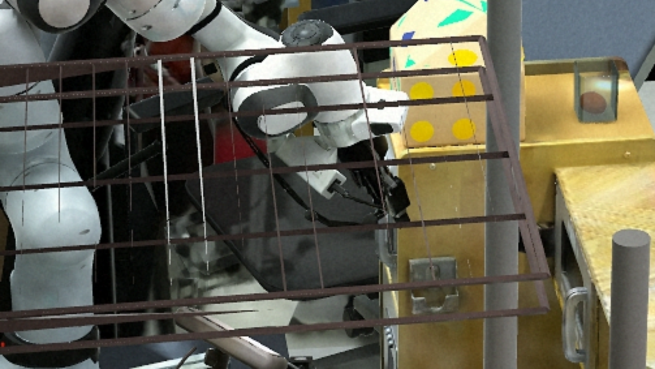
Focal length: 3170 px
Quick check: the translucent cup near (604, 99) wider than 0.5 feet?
No
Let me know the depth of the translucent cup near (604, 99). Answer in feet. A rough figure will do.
15
